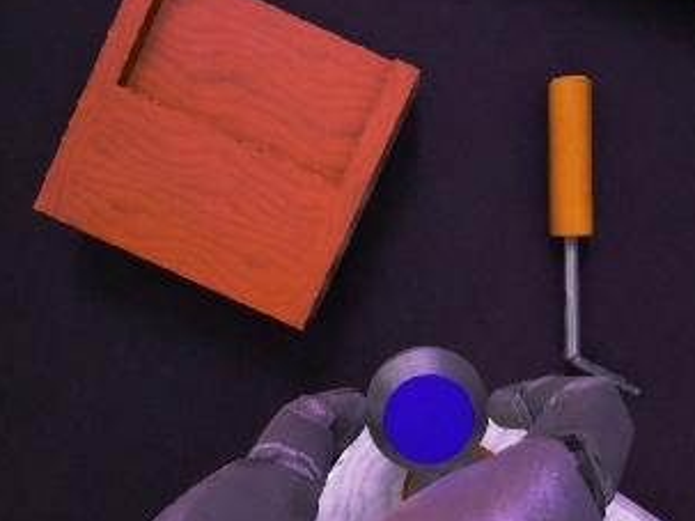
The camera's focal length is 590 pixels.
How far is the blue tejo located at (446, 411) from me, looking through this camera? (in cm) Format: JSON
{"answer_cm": 19.8}

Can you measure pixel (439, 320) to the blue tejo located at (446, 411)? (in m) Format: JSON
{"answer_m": 0.111}

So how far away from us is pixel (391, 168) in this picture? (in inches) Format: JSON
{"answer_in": 11.9}

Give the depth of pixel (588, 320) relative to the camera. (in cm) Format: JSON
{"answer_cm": 29.8}

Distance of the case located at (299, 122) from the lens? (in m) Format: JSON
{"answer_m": 0.269}

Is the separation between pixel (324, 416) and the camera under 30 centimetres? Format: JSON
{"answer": true}

